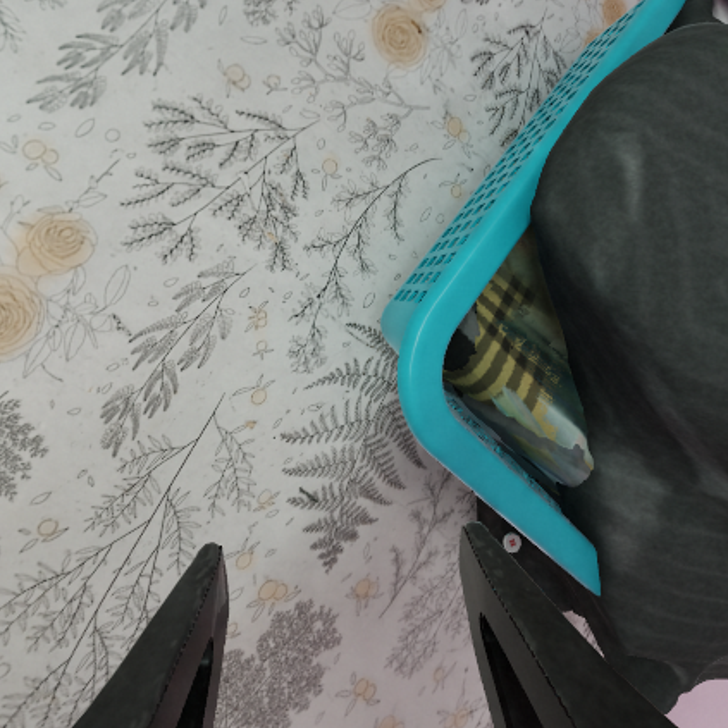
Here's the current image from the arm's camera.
So how far away from us is the surface at (479, 131) in this picture? In cm, please.
25.1 centimetres
If I'm looking through this camera, how far away is the surface at (62, 505)? In cm, please.
20.9 centimetres
Roughly how far is the surface at (524, 498) from the surface at (234, 23) in the actual scene? In cm, please.
25.9 centimetres
Where along the depth axis is the surface at (234, 23), counting from the camera? In cm, please.
17.4 centimetres
Give the depth of the surface at (524, 498) relative to the camera. In cm, please.
18.6 centimetres
How long would a straight line from the surface at (524, 272) to the surface at (271, 715) be? In cm, please.
28.1 centimetres
